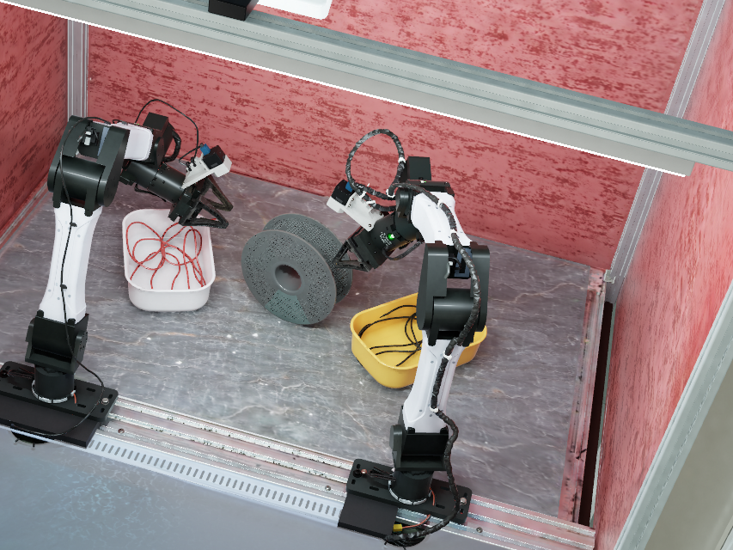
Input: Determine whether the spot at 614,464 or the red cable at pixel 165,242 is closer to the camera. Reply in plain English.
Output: In the depth comparison of the spot at 614,464 and the red cable at pixel 165,242, the closer one is the spot at 614,464.
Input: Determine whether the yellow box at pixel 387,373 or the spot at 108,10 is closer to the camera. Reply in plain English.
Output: In the depth comparison of the yellow box at pixel 387,373 and the spot at 108,10, the closer one is the spot at 108,10.
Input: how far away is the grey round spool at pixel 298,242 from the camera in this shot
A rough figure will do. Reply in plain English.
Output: The grey round spool at pixel 298,242 lies at roughly 2.2 m from the camera.
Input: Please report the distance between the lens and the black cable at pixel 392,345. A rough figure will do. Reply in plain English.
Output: The black cable at pixel 392,345 lies at roughly 2.3 m from the camera.
